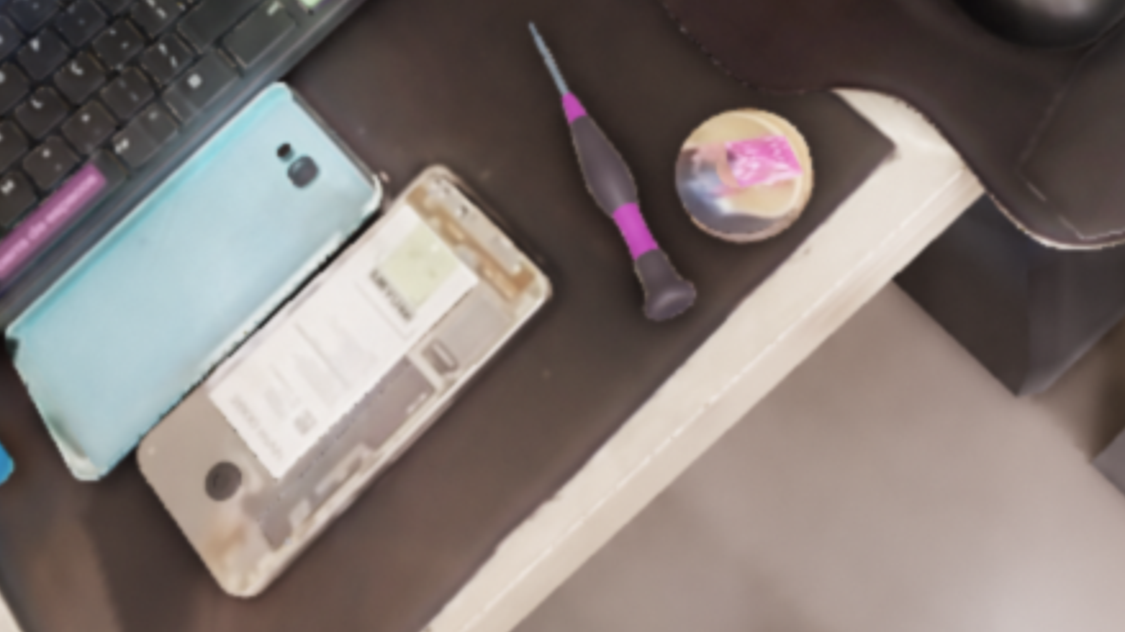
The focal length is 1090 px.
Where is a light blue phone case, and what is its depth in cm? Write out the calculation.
Location: (160, 289)
Opposite edges: (41, 416), (333, 131)
Span in pixels = sqrt((333 - 41)^2 + (416 - 131)^2) = 408 px
True span ≈ 14.5 cm
Distance = focal length * true span / span in pixels = 1090 * 14.5 / 408 = 38.7 cm
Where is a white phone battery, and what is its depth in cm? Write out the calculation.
Location: (330, 327)
Opposite edges: (241, 438), (441, 243)
Span in pixels = sqrt((441 - 241)^2 + (438 - 243)^2) = 279 px
True span ≈ 9.3 cm
Distance = focal length * true span / span in pixels = 1090 * 9.3 / 279 = 36.3 cm
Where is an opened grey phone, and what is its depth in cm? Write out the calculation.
Location: (250, 522)
Opposite edges: (184, 531), (494, 226)
Span in pixels = sqrt((494 - 184)^2 + (531 - 226)^2) = 435 px
True span ≈ 14.2 cm
Distance = focal length * true span / span in pixels = 1090 * 14.2 / 435 = 35.6 cm
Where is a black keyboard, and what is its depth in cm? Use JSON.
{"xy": [124, 83], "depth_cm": 41.8}
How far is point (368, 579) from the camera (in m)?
0.35
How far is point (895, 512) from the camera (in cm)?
104.0
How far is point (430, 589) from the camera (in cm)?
34.4
